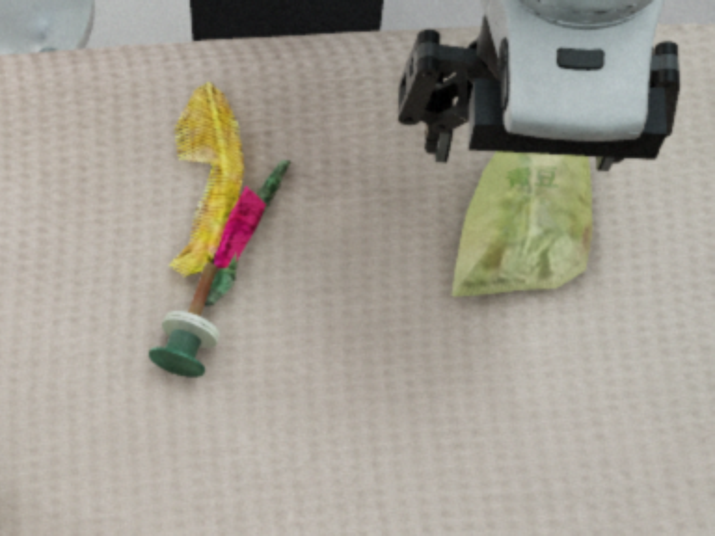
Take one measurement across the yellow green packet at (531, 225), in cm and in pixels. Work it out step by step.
Actual size ~ 7.6 cm
Opposite edges: (463, 222), (591, 229)
Size in the image = sqrt((591 - 463)**2 + (229 - 222)**2) = 128 px
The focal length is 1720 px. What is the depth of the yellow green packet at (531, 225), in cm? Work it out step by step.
Distance = focal length * actual size / size in the image = 1720 * 7.6 / 128 = 102.1 cm
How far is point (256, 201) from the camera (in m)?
1.042
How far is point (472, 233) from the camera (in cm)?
103.0
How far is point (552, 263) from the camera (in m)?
1.018
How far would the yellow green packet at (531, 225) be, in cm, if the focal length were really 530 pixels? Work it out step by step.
Distance = focal length * actual size / size in the image = 530 * 7.6 / 128 = 31.5 cm
